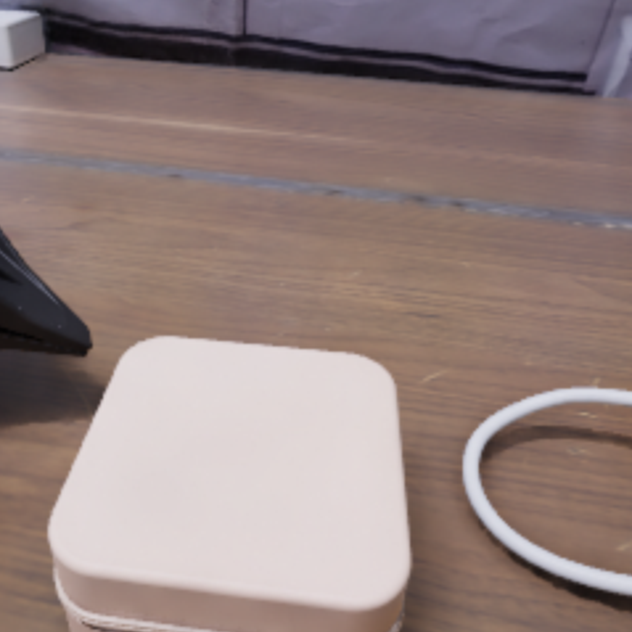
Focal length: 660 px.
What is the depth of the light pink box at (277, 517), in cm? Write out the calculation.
True size ~ 9.6 cm
Opposite edges: (63, 485), (409, 537)
Size in the image = sqrt((409 - 63)**2 + (537 - 485)**2) = 350 px
Distance = focal length * true size / size in the image = 660 * 9.6 / 350 = 18.1 cm
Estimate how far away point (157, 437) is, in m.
0.203
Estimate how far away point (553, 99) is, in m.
0.638
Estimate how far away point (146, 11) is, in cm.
70.1
